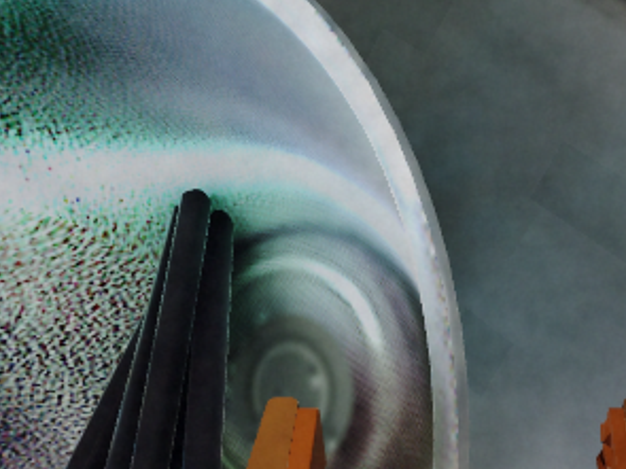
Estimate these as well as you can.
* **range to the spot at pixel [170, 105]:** 10.1 in.
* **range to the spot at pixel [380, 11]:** 10.5 in.
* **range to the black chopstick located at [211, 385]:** 9.5 in.
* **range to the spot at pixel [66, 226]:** 11.3 in.
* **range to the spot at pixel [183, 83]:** 9.8 in.
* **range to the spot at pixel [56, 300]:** 11.6 in.
